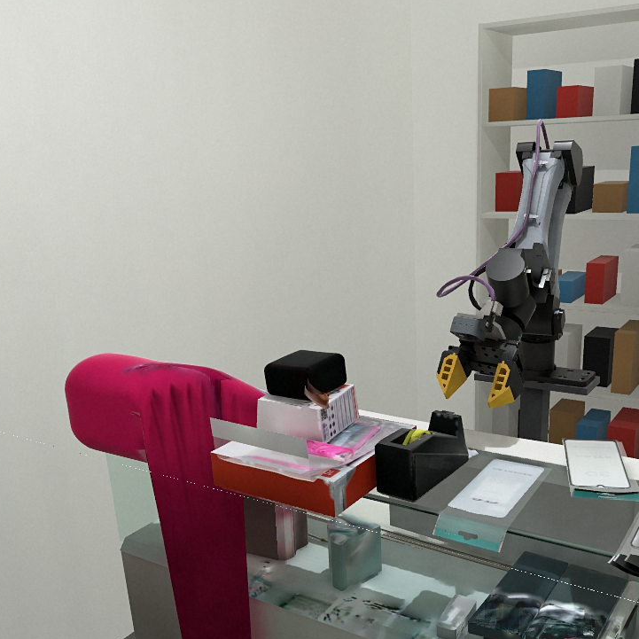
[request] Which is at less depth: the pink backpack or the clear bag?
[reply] clear bag
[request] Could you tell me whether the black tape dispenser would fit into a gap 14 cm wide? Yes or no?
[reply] yes
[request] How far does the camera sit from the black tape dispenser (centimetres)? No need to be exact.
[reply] 98
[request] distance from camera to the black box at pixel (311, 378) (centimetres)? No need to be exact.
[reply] 97
